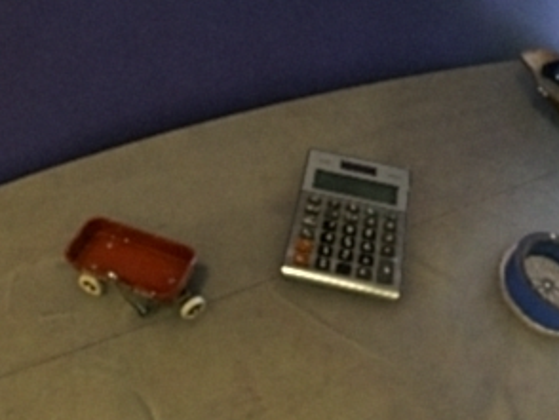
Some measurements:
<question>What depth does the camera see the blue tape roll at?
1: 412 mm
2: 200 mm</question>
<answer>1</answer>
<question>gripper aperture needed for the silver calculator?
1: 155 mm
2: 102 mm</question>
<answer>2</answer>
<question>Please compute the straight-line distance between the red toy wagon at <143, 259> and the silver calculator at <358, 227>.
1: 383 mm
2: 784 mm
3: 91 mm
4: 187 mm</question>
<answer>4</answer>
